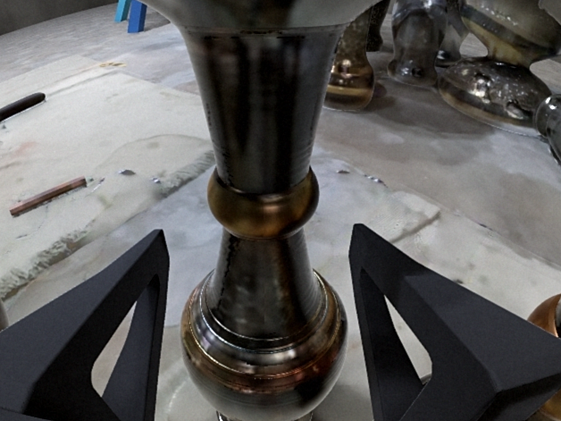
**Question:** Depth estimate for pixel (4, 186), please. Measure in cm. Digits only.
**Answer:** 51.3

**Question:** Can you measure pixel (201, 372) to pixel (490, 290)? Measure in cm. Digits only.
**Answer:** 35.0

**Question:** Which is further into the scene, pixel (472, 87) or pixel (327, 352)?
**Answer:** pixel (472, 87)

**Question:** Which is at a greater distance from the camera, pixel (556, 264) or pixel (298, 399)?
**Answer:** pixel (556, 264)

